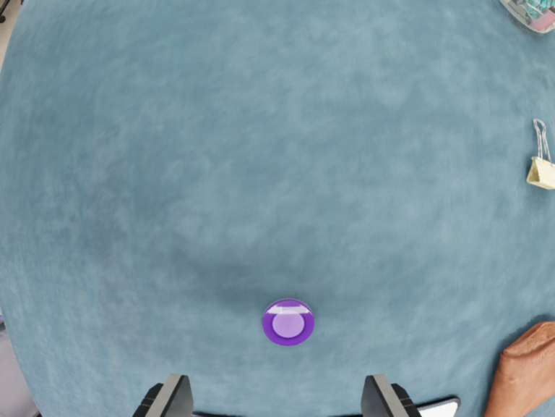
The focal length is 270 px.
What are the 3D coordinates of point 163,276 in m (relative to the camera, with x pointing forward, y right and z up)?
(0.153, -0.069, -0.042)

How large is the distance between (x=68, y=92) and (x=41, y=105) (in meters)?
0.033

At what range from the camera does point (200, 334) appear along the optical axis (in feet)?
0.508

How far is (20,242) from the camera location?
0.512ft

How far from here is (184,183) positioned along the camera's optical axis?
0.150 metres

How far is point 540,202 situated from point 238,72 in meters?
0.243

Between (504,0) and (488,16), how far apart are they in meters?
0.033

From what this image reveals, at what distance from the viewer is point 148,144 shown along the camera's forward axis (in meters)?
0.149

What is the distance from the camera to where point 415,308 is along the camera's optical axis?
0.151m

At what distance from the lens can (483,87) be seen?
142mm

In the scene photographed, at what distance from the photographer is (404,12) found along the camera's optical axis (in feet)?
0.462

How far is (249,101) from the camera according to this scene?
14.7 cm

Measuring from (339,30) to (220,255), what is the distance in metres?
0.156

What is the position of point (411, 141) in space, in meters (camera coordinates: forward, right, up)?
(0.146, 0.080, 0.040)
